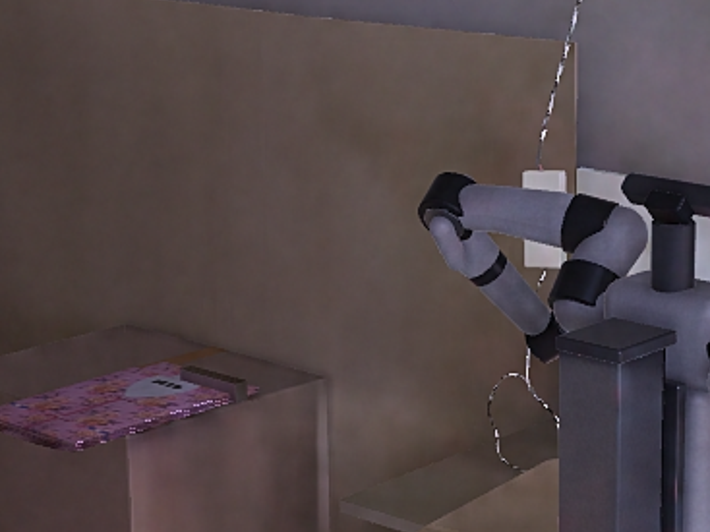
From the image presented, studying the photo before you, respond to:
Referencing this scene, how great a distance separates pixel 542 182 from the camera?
4025 millimetres

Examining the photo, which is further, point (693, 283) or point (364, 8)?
point (364, 8)

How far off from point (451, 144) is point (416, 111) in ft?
0.319

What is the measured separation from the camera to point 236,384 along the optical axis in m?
4.445

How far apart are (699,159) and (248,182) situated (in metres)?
1.076

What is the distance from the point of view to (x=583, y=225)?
322.2cm

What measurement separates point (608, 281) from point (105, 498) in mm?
1524

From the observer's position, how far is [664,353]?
303.9 centimetres

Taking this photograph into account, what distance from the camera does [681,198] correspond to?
3038 millimetres

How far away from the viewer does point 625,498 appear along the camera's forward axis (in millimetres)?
3012

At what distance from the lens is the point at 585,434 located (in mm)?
3016

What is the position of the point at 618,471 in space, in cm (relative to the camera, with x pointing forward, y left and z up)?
(299.2, -34.2, -26.7)

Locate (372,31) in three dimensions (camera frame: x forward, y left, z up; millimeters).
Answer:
(4396, -33, 446)

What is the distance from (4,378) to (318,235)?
27.52 inches

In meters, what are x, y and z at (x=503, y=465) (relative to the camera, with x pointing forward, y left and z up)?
(4.024, -0.260, -0.348)

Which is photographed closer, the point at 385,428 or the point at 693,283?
the point at 693,283

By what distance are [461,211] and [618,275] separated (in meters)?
0.263

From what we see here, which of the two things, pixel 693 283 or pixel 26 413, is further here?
pixel 26 413

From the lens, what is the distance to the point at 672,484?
308.2 centimetres

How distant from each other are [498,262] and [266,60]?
1.298 metres

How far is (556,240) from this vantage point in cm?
325.6
